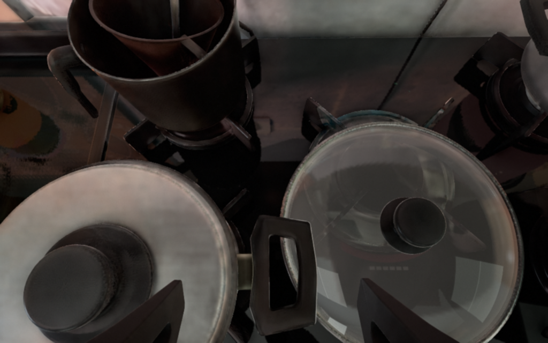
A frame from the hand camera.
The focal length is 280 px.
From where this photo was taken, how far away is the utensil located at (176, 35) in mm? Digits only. 300
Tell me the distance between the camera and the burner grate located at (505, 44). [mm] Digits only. 381
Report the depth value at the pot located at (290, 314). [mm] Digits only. 187
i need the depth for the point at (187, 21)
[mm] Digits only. 303
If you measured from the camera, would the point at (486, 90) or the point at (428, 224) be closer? point at (428, 224)
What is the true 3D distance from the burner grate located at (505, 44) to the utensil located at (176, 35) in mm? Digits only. 431
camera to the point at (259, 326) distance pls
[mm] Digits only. 185
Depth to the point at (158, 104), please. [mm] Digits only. 262
